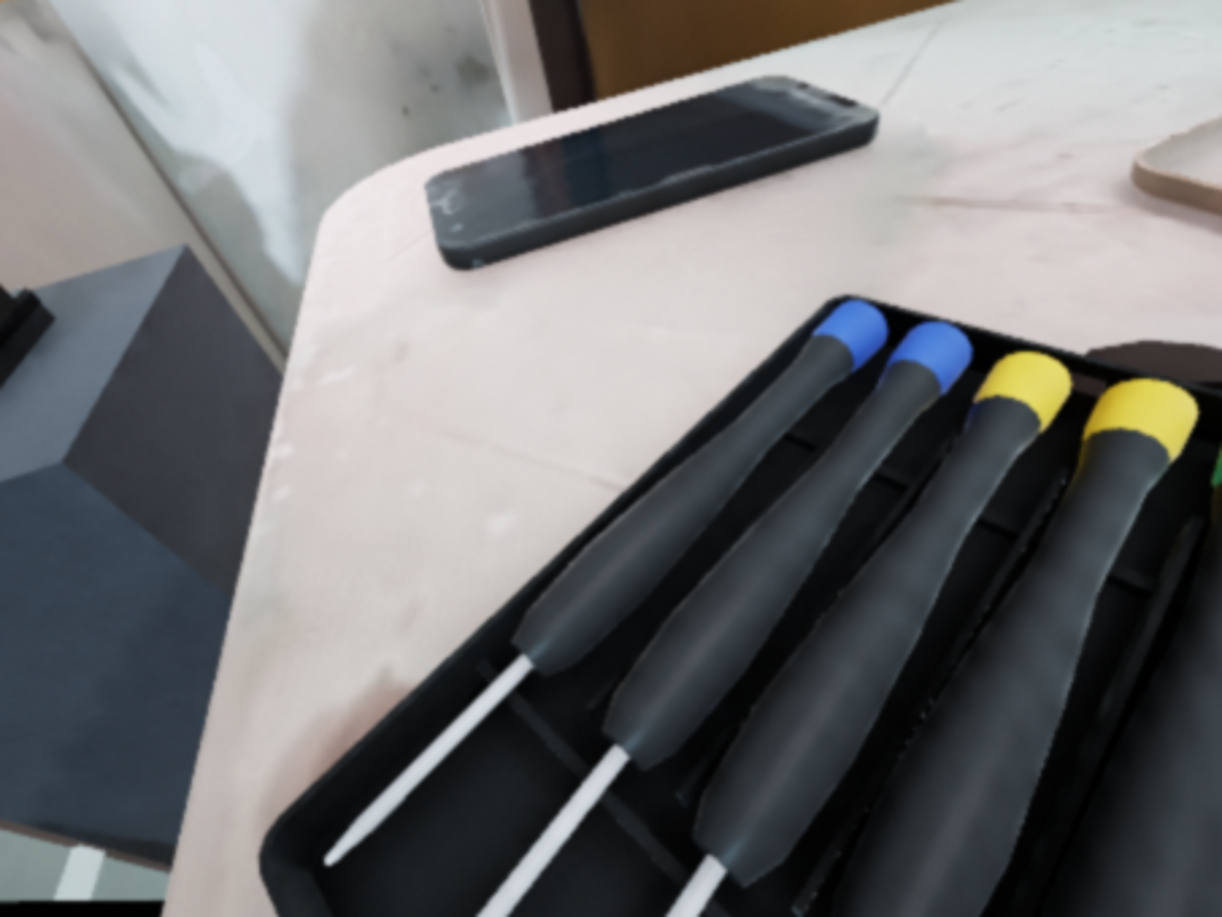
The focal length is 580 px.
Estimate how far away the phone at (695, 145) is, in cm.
18.7
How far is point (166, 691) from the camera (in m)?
0.211
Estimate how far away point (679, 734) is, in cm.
6.3
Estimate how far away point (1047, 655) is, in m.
0.059
